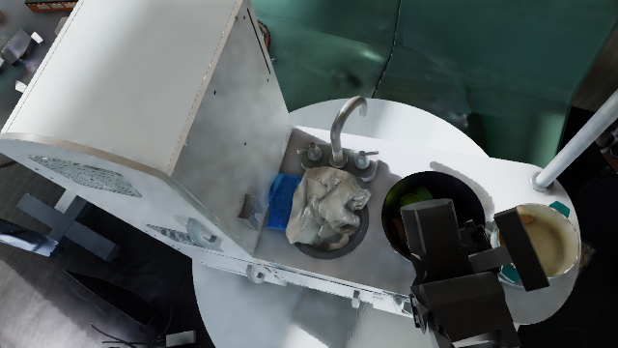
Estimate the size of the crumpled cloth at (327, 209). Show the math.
True size: about 16.1 cm
Edge pixels: (317, 248), (339, 170)
Size in the image = sqrt((339 - 317)^2 + (248 - 170)^2) = 81 px
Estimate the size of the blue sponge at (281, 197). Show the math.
True size: about 11.7 cm
Edge pixels: (272, 228), (288, 174)
Size in the image = sqrt((288 - 272)^2 + (228 - 174)^2) = 56 px
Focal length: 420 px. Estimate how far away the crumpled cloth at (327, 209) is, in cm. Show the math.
Distance = focal length * true size / size in the image = 420 * 16.1 / 81 = 83.5 cm
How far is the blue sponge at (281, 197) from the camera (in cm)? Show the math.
Distance = focal length * true size / size in the image = 420 * 11.7 / 56 = 87.8 cm
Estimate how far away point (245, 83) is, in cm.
63.9
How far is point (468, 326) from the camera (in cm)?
36.5
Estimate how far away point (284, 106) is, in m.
0.84
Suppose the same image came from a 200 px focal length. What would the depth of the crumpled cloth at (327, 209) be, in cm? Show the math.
Distance = focal length * true size / size in the image = 200 * 16.1 / 81 = 39.8 cm
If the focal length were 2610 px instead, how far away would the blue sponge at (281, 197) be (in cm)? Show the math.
Distance = focal length * true size / size in the image = 2610 * 11.7 / 56 = 545.3 cm
